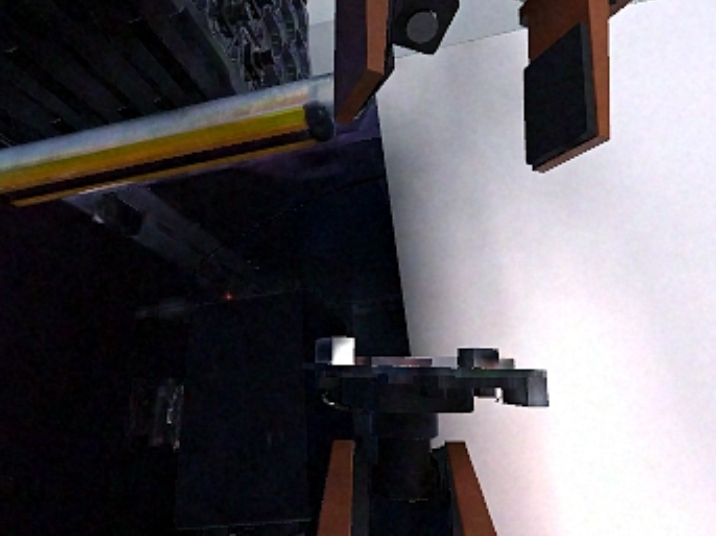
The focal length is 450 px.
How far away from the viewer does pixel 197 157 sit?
1.077 ft

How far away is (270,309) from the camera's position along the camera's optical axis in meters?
0.412

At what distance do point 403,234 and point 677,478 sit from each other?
0.539 feet

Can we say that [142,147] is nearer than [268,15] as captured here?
Yes

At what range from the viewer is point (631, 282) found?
0.221m

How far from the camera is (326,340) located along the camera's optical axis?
0.314 feet

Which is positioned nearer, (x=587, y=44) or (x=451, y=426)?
(x=587, y=44)

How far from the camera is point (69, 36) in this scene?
0.281m

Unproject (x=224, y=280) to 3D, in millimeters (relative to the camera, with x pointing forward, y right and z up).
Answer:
(681, -200, -13)

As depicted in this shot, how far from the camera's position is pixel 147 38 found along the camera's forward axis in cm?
29.6

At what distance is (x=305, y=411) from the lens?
0.376 m

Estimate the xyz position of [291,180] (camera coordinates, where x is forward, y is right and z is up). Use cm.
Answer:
(44.9, -6.7, 9.3)

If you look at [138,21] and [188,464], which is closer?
[138,21]

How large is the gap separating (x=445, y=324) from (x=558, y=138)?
0.128 metres

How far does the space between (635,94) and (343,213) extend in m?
0.334

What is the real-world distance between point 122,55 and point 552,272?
313 mm

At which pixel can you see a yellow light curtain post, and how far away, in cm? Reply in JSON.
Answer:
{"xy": [205, 140], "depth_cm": 30.6}

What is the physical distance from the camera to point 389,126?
0.280 metres
